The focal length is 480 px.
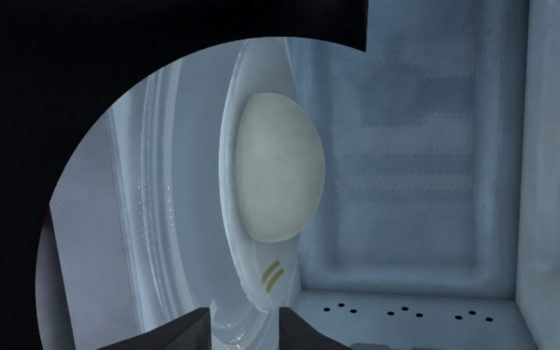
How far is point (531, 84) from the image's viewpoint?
0.33 m

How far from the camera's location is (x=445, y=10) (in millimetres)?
361

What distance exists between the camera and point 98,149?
0.15m

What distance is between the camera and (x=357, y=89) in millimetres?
390

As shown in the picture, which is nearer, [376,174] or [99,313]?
[99,313]

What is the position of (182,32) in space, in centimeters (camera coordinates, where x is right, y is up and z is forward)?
(-0.4, 0.5, 1.7)

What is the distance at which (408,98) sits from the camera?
0.38 metres

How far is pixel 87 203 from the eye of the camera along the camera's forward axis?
161 mm

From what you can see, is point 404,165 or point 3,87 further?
point 404,165

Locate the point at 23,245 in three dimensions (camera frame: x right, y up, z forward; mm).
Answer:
(-9, -2, 16)

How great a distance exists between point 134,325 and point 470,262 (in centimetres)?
31.5

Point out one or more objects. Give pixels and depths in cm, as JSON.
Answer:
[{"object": "steamed bun", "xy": [267, 198], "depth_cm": 24.5}]

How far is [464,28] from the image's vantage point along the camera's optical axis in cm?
36.1

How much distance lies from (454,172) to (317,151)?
17.3 centimetres

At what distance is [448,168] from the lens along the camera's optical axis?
15.26 inches

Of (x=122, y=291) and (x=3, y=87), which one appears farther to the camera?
(x=122, y=291)

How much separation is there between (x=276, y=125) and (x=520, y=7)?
0.22m

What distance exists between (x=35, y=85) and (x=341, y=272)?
16.56 inches
